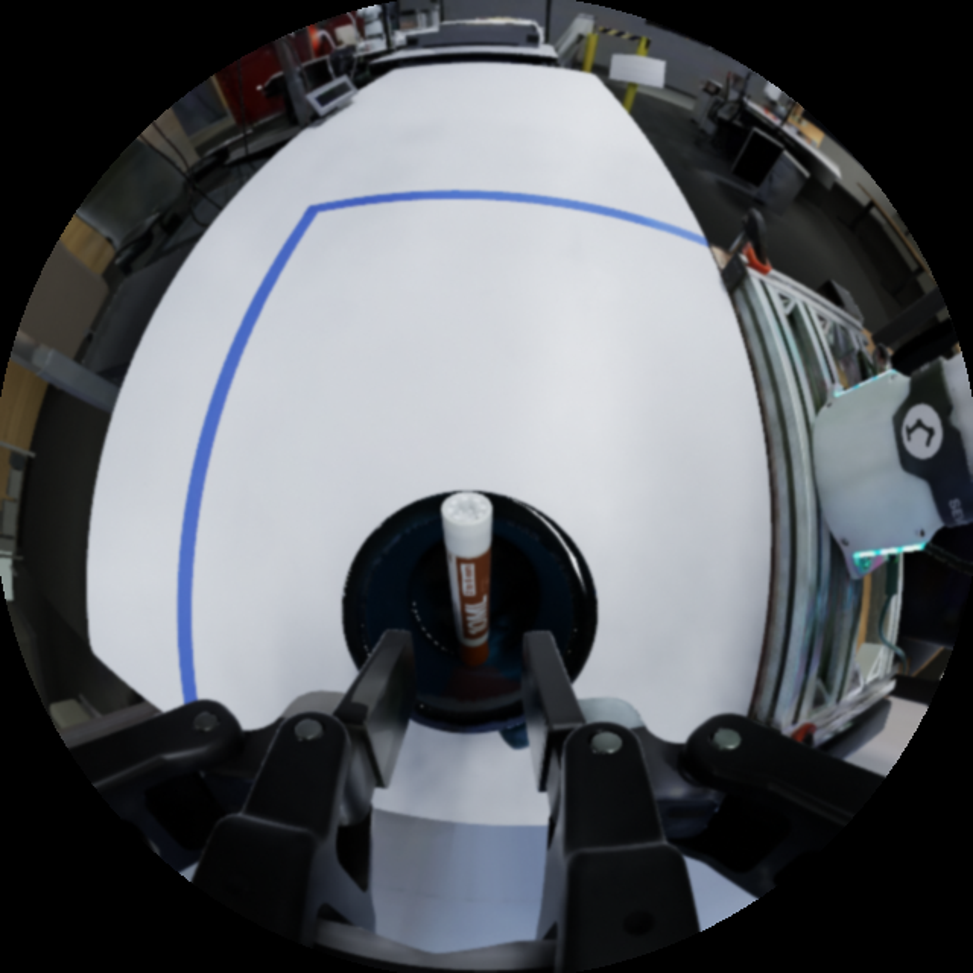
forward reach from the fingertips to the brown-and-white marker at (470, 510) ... 4.7 cm
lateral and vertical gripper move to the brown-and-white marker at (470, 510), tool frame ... 0.1 cm left, 3.6 cm up
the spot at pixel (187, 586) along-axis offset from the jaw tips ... 12.5 cm
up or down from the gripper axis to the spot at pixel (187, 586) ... down
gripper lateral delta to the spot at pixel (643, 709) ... 12.2 cm right
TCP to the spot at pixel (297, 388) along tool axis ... 17.0 cm
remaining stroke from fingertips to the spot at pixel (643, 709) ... 10.5 cm
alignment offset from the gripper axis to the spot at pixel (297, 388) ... 15.2 cm left, 11.8 cm up
